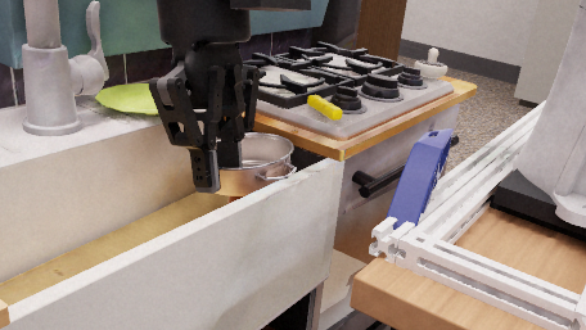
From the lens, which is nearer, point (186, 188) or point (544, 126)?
point (544, 126)

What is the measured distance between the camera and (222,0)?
45.4 centimetres

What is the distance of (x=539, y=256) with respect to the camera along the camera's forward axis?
1.311 feet

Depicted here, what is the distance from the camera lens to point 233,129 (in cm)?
52.1

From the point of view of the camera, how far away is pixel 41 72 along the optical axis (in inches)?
19.80

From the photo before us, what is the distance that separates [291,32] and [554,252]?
0.582m

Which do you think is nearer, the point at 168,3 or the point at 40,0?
the point at 168,3

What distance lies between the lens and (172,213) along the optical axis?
1.972ft

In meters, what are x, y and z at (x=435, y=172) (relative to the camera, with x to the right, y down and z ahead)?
(0.102, 0.006, 0.403)

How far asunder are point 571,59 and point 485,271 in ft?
0.641

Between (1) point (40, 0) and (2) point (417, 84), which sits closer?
(1) point (40, 0)

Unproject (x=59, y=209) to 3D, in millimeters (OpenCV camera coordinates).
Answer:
(-203, 40, 512)

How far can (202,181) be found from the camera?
0.490 metres

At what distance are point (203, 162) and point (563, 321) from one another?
300 millimetres

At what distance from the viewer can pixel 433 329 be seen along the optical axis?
334mm

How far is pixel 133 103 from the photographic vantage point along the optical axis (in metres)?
0.607

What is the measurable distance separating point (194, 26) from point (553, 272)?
0.322 m
